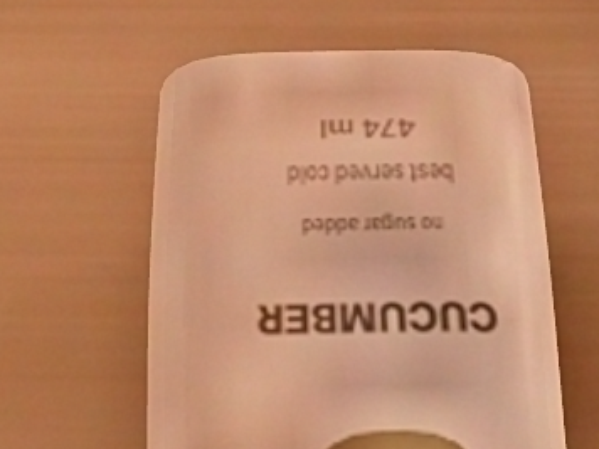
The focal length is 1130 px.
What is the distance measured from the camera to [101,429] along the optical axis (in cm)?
20.0

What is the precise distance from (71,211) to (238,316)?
0.270ft

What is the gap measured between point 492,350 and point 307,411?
0.025 metres

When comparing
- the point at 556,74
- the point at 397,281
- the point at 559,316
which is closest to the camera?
the point at 397,281

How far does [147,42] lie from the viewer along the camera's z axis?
0.786 feet

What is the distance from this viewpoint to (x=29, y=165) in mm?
226

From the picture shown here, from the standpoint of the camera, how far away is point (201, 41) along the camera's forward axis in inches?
9.43

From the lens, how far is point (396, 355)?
0.145m

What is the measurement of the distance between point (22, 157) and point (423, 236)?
10.4 cm

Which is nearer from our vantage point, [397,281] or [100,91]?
[397,281]

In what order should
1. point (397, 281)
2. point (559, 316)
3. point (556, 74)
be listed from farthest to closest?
point (556, 74) > point (559, 316) > point (397, 281)

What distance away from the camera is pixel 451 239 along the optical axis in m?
0.153

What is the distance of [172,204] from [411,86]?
39 mm

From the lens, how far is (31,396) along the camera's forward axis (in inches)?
8.00

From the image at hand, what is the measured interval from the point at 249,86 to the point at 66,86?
81 millimetres

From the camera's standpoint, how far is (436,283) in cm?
15.0

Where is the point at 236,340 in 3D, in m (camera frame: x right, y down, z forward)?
(-0.008, 0.015, 0.147)

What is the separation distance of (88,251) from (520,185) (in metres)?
0.092

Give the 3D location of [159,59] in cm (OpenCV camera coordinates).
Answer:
(-3.0, -3.5, 23.7)

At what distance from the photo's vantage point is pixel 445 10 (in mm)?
242

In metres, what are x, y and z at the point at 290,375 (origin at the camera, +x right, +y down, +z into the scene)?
(-0.001, 0.019, 0.144)

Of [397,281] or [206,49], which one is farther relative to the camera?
[206,49]

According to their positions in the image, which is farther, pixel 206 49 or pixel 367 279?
pixel 206 49
